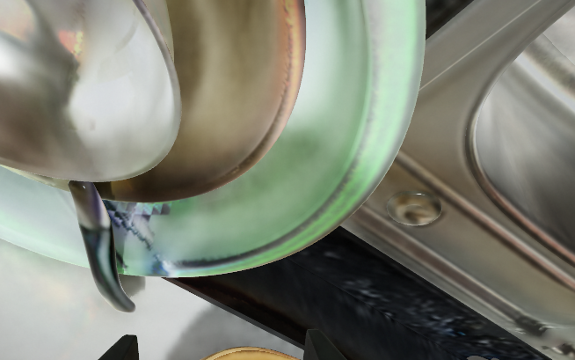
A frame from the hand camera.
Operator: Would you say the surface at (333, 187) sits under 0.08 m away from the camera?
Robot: No.
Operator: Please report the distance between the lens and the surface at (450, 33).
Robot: Approximately 0.230 m.
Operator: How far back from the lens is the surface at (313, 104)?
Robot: Approximately 0.220 m.
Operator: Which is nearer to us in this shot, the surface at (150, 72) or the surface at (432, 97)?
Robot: The surface at (150, 72).
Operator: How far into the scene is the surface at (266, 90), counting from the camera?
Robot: Approximately 0.185 m.
